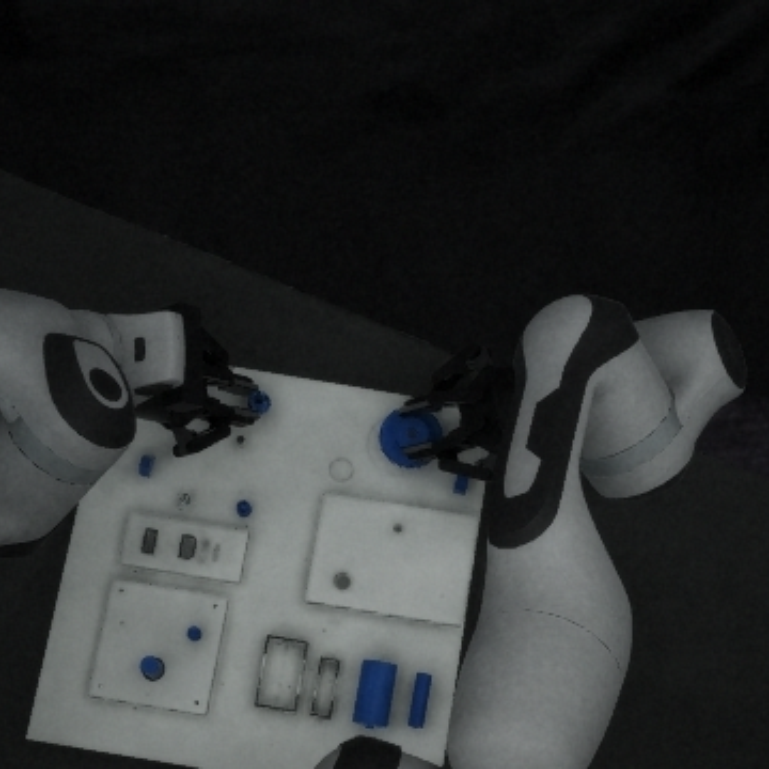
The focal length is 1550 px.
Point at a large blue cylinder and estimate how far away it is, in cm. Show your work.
Position in the image: (374, 699)
Edge pixels: (369, 728), (380, 662)
Size in the image = sqrt((380 - 369)^2 + (728 - 662)^2) = 67 px
True size ≈ 6.1 cm
Depth = focal length * true size / size in the image = 1550 * 6.1 / 67 = 141.1 cm
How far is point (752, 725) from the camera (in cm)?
147.1
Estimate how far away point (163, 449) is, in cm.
150.9
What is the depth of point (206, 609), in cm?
146.0
